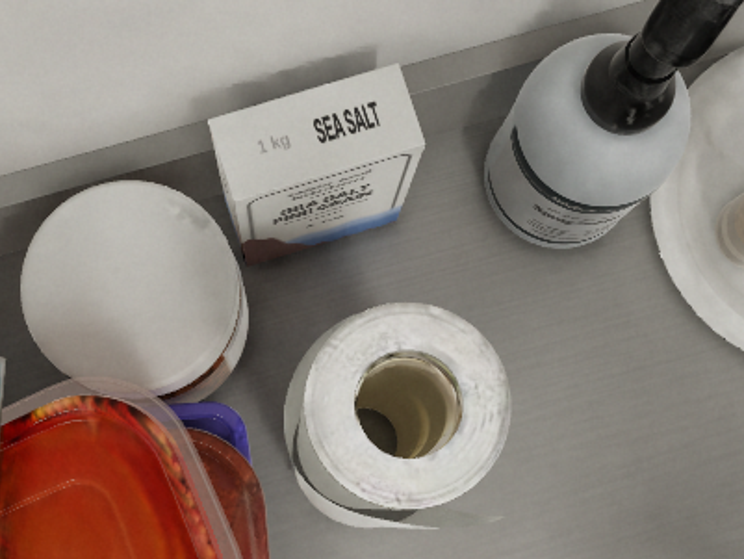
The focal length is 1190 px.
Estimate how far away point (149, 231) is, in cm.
63.7
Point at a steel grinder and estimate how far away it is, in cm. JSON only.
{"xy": [741, 223], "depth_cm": 72.7}
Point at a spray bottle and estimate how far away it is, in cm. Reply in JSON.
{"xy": [553, 195], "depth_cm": 66.4}
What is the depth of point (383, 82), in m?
0.607
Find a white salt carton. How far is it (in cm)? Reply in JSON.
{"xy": [279, 158], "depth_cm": 60.1}
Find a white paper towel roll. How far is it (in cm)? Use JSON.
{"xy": [464, 415], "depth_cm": 48.0}
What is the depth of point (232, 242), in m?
0.766
